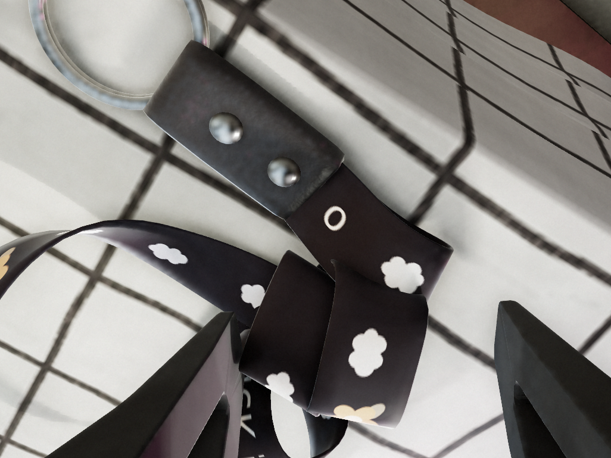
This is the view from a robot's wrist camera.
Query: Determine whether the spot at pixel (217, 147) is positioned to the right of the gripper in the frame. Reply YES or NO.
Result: NO
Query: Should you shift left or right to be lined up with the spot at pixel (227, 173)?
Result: left
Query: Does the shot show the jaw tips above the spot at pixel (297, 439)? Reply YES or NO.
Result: YES
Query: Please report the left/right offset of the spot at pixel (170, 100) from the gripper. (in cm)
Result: left: 3.4
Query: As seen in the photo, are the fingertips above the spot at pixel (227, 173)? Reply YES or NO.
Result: NO
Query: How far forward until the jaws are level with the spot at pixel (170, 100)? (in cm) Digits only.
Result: 1.2
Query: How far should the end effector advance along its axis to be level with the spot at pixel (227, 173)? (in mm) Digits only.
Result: 12
